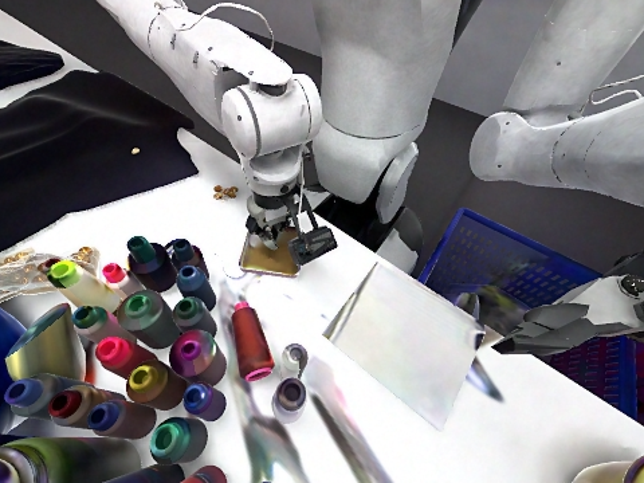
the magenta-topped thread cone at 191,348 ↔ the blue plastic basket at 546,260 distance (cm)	127
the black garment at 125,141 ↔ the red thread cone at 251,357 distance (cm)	64
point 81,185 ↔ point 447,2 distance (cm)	73
